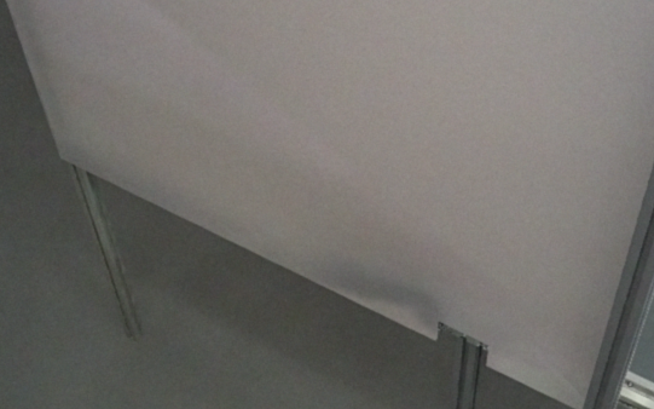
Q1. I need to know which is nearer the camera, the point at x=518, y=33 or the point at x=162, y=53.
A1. the point at x=518, y=33

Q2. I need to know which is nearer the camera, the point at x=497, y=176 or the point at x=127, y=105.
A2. the point at x=497, y=176

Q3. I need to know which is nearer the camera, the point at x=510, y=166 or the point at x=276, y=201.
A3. the point at x=510, y=166

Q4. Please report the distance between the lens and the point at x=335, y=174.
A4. about 2.03 meters

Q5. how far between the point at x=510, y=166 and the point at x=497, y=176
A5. about 0.04 meters

